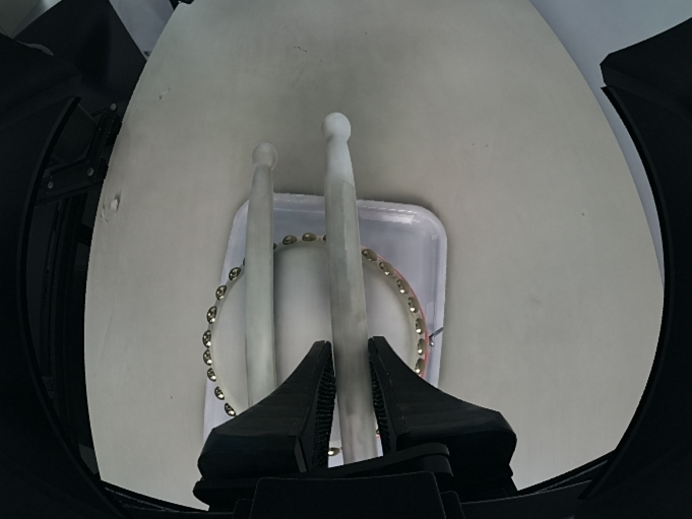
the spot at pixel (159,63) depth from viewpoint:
37.0 cm.
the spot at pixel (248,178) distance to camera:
30.4 cm.
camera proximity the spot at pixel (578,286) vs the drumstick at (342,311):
The drumstick at (342,311).
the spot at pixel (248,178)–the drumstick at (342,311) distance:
23.3 cm.
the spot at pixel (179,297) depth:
27.7 cm.
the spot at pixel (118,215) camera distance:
30.3 cm.
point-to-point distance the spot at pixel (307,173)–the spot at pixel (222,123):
13.2 cm.
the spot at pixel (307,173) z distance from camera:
30.2 cm.
